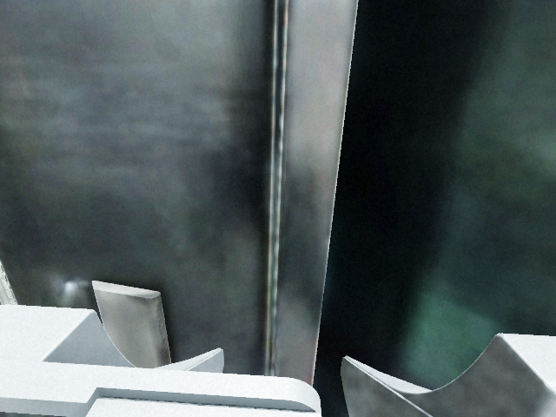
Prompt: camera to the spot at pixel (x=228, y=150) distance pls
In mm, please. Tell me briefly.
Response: That's 142 millimeters.

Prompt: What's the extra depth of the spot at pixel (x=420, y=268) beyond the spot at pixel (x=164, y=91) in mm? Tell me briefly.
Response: Roughly 30 millimeters farther from the camera.

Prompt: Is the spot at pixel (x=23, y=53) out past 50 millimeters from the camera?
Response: yes

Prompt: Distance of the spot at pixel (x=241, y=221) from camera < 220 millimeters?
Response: yes

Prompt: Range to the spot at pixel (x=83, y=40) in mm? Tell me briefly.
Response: Looks like 119 millimeters.

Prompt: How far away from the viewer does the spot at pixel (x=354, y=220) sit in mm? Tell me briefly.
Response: Looks like 179 millimeters.

